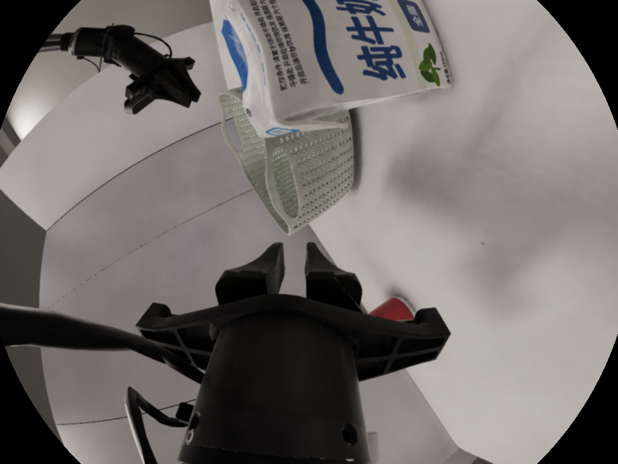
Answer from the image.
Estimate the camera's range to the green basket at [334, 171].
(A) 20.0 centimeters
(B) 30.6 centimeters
A
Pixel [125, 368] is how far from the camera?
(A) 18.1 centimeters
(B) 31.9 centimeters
B
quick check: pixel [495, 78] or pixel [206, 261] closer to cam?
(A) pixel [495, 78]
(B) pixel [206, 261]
A
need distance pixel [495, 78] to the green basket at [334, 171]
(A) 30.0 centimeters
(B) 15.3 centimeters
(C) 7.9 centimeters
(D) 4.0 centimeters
B
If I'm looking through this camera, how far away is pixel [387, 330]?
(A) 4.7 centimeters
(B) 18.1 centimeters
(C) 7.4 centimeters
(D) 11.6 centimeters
C
